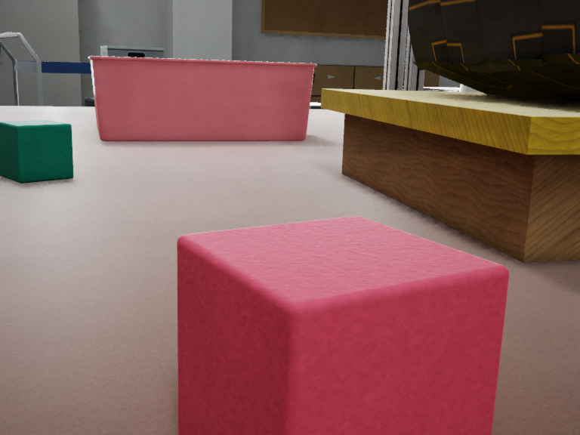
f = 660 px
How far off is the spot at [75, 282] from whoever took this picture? Somewhere near 32.6cm.
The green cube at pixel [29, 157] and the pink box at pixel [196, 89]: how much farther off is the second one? My estimate is 33.1cm.
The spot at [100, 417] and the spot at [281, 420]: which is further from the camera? Looks like the spot at [100, 417].
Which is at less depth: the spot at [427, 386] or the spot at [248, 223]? Should be the spot at [427, 386].
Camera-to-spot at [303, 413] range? 13.3cm.
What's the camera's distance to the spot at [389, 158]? Somewhere near 56.6cm.
